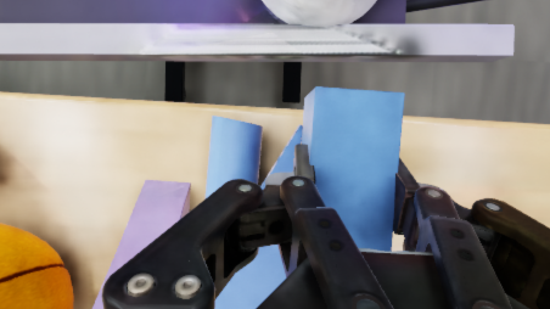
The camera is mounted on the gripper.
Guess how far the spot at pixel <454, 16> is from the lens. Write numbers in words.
Forty-eight inches
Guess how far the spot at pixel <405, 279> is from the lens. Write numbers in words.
Three inches
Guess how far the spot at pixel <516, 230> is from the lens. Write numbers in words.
Four inches
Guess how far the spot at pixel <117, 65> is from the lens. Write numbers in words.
Fifty-one inches
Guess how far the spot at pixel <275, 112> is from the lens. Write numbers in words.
Eleven inches
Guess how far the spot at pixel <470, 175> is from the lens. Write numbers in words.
Eleven inches
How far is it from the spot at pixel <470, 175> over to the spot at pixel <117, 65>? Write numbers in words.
Fifty-one inches
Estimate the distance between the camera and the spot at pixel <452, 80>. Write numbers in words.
Forty-nine inches
